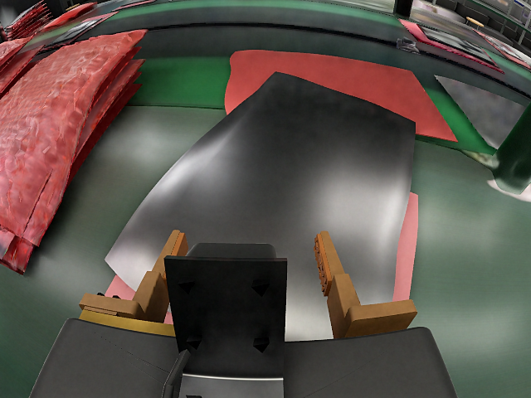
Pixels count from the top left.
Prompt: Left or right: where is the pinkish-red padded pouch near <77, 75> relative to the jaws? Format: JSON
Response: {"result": "left"}

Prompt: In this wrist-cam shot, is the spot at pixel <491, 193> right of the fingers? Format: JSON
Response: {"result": true}

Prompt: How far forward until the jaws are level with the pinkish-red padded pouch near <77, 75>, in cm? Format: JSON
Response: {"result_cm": 14}

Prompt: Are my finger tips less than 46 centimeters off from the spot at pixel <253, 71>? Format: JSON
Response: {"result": true}

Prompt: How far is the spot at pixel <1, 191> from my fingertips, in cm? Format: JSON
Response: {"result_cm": 22}

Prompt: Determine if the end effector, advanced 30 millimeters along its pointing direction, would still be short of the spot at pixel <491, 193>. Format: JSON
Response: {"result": true}

